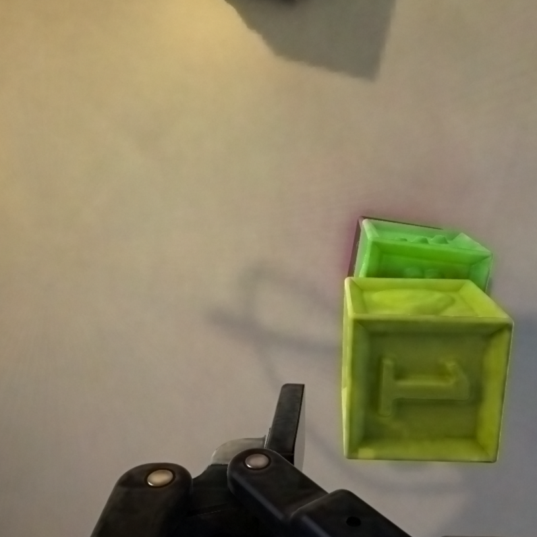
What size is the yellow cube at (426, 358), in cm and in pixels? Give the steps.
Actual span: about 7.3 cm
Endpoints: (424, 461), (429, 278)
Span in pixels = sqrt((429 - 424)^2 + (461 - 278)^2) = 183 px
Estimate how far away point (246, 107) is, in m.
0.310
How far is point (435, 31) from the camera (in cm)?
30.0
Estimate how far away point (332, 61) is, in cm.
30.4
